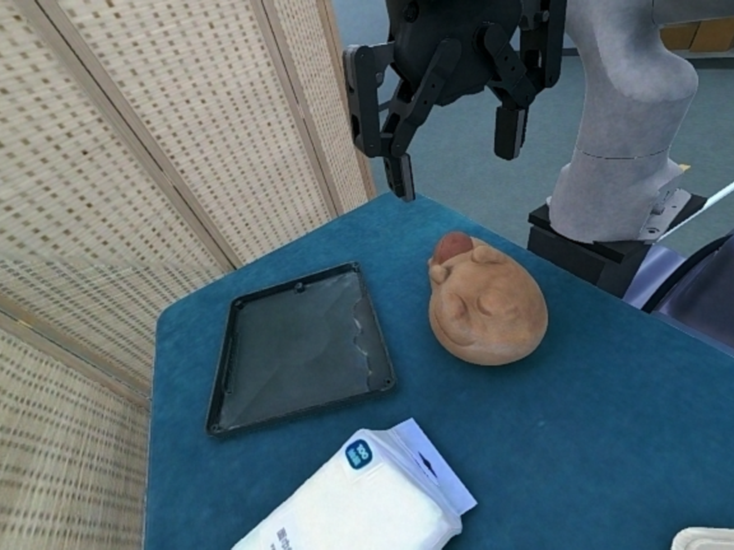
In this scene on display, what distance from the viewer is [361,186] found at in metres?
1.645

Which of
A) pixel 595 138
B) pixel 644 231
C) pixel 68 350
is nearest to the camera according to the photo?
pixel 595 138

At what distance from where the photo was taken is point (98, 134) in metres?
0.680

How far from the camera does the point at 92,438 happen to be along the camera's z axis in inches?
25.30

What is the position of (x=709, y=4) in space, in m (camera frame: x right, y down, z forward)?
(0.334, -0.265, 0.300)

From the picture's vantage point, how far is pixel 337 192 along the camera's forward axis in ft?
4.089

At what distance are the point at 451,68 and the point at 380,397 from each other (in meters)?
0.379

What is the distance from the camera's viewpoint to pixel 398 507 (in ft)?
0.869

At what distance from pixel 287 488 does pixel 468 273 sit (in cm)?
34.9

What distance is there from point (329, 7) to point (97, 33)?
88.8 centimetres

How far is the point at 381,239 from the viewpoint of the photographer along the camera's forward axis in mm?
667

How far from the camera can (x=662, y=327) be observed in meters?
0.396

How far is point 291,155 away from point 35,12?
63.6 centimetres

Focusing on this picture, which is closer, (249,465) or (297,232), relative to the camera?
(249,465)

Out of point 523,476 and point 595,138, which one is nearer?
point 523,476

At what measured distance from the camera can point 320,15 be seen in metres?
1.188

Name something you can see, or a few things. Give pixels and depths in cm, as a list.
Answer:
- brown plush toy (465, 318): 33.6 cm
- black tray (331, 311): 54.2 cm

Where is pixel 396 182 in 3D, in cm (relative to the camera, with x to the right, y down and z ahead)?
(2.1, -6.8, 21.8)
